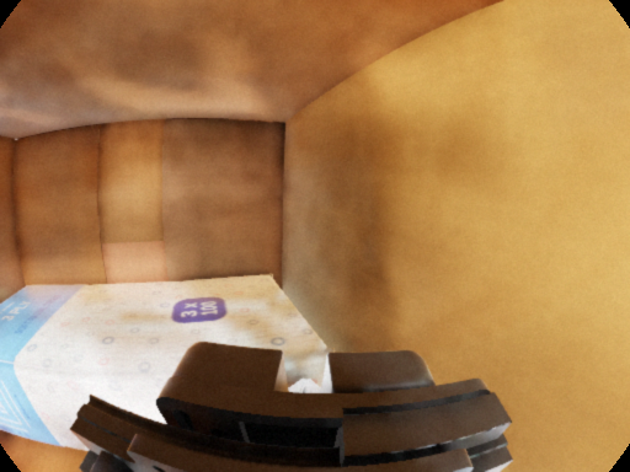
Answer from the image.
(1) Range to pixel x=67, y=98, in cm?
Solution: Measured from the camera, pixel x=67, y=98 is 10.6 cm away.
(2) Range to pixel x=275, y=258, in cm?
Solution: Measured from the camera, pixel x=275, y=258 is 28.4 cm away.
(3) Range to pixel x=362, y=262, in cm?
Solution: Measured from the camera, pixel x=362, y=262 is 13.9 cm away.
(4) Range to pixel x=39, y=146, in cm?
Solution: Measured from the camera, pixel x=39, y=146 is 15.1 cm away.
